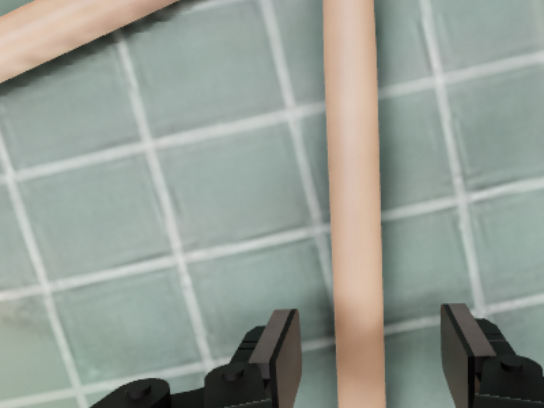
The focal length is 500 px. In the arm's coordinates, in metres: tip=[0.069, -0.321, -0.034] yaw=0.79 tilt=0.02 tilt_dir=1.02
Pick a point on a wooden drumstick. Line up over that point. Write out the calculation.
Wooden drumstick: at (354, 227)
Spot straight below the gripper: (369, 333)
Offset right in the image ≈ -0.003 m
Offset up in the image ≈ 0.033 m
Image right, in the arm's axes = (cos(yaw), sin(yaw)) = (cos(0.79), sin(0.79)) = (0.704, 0.710)
Image up, in the arm's axes = (-sin(yaw), cos(yaw)) = (-0.710, 0.704)
Move = offset right × image right + offset up × image up = -0.003 × (0.704, 0.710) + 0.033 × (-0.710, 0.704) = (-0.026, 0.021) m
New position = tip + move = (0.069, -0.321) + (-0.026, 0.021) = (0.043, -0.300) m
Distance to move = √((-0.026)² + 0.021²) = 0.033 m
Already lined up (within 0.02 m)? 0.033 ≥ 0.02, so no
